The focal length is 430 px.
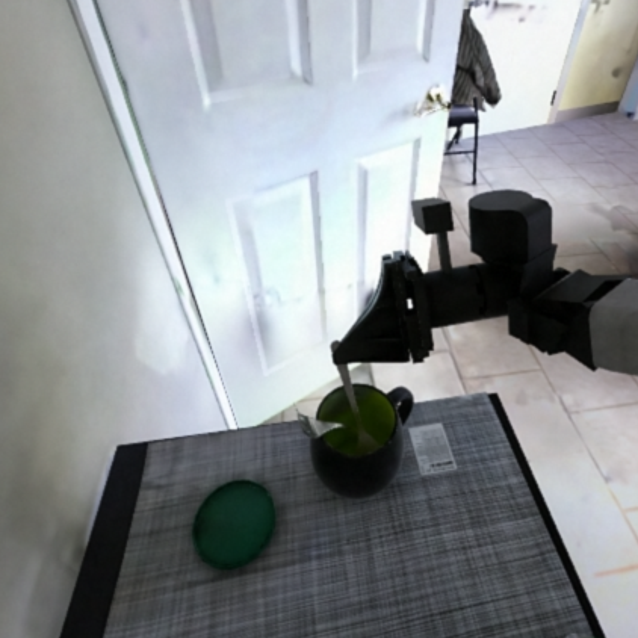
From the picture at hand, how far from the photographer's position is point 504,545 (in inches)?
18.35

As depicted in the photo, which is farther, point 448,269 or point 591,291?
point 448,269

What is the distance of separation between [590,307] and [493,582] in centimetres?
30.8

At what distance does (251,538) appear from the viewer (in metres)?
0.499

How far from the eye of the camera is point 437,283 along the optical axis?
39.7 centimetres

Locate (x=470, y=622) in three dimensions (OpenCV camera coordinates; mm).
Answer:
(148, 284, 428)

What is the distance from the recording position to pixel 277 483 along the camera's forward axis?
53.9 cm

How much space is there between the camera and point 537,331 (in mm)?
345

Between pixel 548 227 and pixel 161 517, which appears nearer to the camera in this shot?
pixel 548 227

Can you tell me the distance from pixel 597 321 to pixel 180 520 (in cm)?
46.9

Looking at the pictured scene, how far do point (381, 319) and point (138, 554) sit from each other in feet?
1.148

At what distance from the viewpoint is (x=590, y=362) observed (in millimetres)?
320

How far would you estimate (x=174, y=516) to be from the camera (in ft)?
1.729

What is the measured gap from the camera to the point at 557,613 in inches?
16.53

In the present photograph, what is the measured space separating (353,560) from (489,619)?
0.459ft

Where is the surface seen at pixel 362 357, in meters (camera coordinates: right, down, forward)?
(0.047, 0.037, 0.443)

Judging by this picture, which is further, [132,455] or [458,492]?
[132,455]
